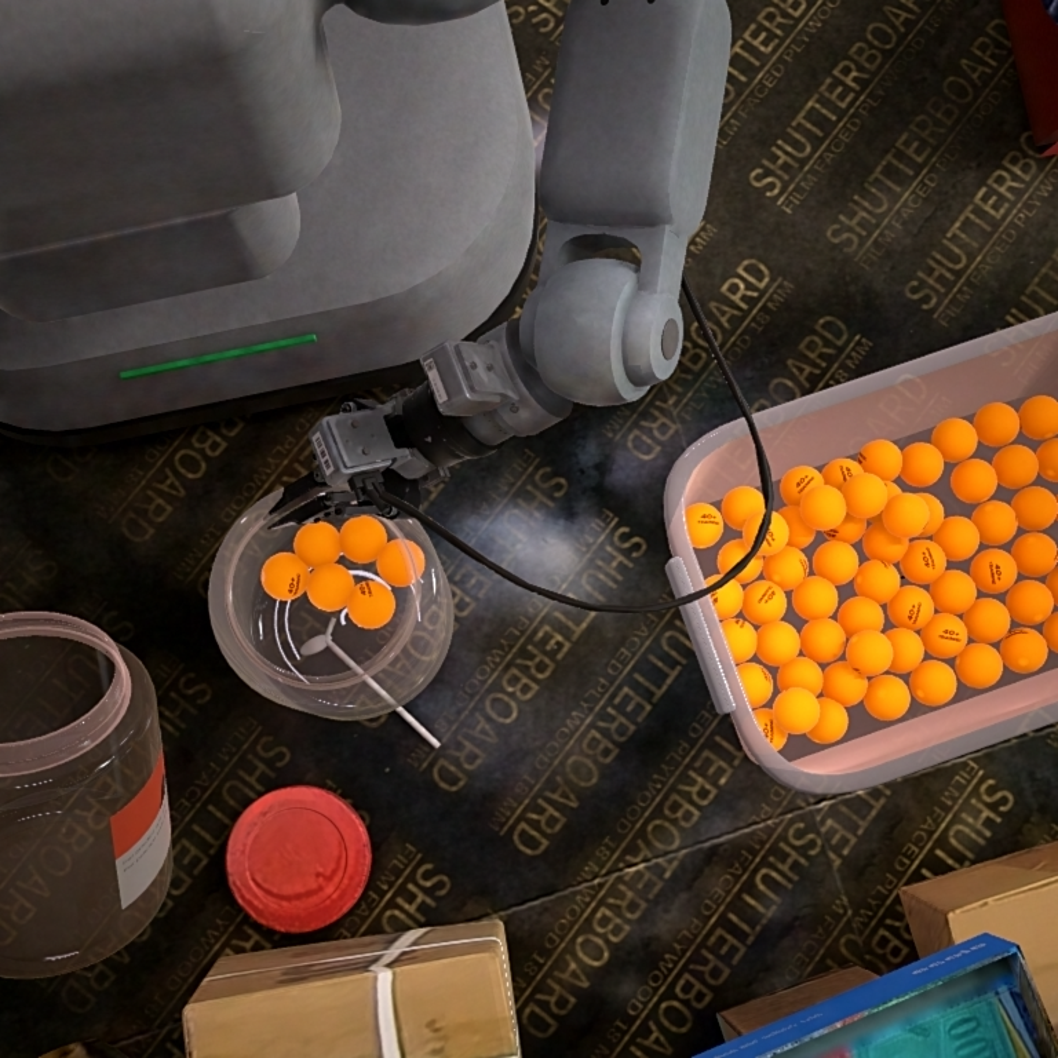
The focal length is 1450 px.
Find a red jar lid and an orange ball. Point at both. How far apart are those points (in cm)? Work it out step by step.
Red jar lid: pixel (287, 857), depth ~ 129.2 cm
Orange ball: pixel (952, 448), depth ~ 133.9 cm
Gap in the image plane ~ 70.8 cm
Depth gap = 133.9 - 129.2 = 4.7 cm
Distance = sqrt(gap in the image plane**2 + depth gap**2) = sqrt(70.8**2 + 4.7**2) = 71.0 cm
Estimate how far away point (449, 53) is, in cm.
116.7
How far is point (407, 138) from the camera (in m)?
1.153
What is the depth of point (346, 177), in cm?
114.5
